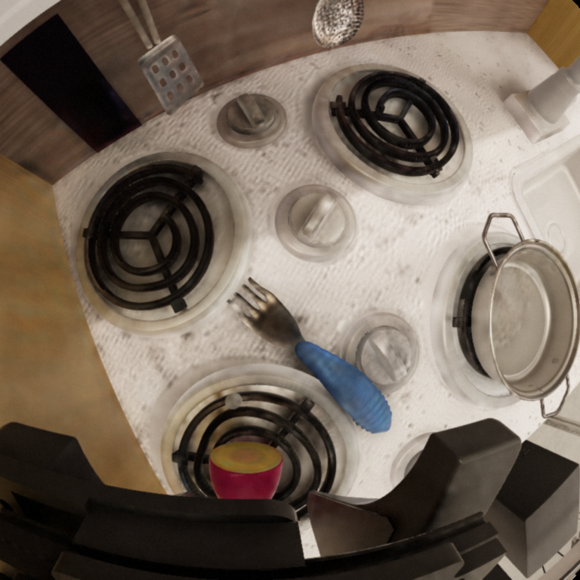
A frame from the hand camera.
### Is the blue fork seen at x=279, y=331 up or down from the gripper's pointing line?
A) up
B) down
A

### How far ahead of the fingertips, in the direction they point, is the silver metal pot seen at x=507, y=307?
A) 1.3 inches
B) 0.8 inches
A

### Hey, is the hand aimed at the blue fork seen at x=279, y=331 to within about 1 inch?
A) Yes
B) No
B

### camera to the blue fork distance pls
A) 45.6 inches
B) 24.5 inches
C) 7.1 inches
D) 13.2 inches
C

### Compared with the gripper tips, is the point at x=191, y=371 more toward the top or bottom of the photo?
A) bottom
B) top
B

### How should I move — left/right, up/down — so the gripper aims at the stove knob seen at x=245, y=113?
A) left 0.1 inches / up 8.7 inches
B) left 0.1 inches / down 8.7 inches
A

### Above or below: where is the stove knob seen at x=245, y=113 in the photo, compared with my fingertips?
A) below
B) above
B

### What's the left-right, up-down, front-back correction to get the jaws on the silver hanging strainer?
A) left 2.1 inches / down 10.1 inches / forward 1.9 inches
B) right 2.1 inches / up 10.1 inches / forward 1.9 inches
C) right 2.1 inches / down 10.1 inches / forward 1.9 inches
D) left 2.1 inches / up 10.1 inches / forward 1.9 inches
B

